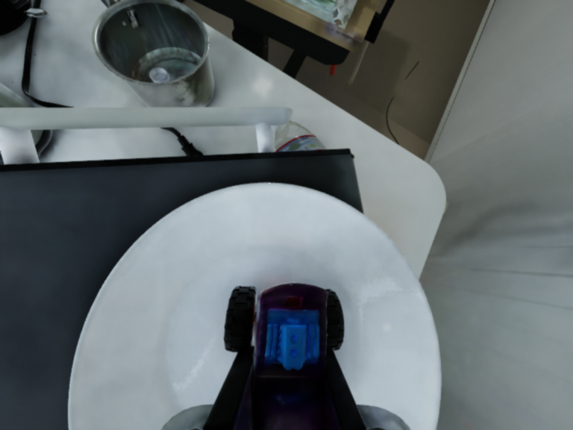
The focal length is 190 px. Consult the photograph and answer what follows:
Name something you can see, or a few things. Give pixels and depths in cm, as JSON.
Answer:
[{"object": "power cord", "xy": [27, 69], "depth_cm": 31.2}, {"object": "toy car", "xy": [289, 335], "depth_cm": 6.2}]

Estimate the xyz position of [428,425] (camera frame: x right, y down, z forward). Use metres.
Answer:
(0.069, 0.102, 0.091)

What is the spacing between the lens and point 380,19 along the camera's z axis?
490mm

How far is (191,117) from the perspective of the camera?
0.123 metres

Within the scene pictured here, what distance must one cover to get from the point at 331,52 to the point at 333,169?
52.4cm

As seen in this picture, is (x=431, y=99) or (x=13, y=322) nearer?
(x=13, y=322)

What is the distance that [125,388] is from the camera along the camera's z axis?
0.088m

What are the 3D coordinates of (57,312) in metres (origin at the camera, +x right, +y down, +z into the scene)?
(-0.119, 0.051, 0.098)

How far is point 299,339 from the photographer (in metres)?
0.062

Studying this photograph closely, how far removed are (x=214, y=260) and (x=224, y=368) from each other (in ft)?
0.191

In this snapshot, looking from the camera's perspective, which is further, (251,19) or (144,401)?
(251,19)

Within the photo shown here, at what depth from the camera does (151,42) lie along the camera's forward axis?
32.6 centimetres

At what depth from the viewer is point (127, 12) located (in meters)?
0.282

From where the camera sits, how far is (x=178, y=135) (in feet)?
0.980

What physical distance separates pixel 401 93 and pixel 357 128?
55.26 inches

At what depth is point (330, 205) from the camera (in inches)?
4.27

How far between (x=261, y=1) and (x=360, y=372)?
2.212 feet

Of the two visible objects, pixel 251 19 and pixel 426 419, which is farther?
pixel 251 19
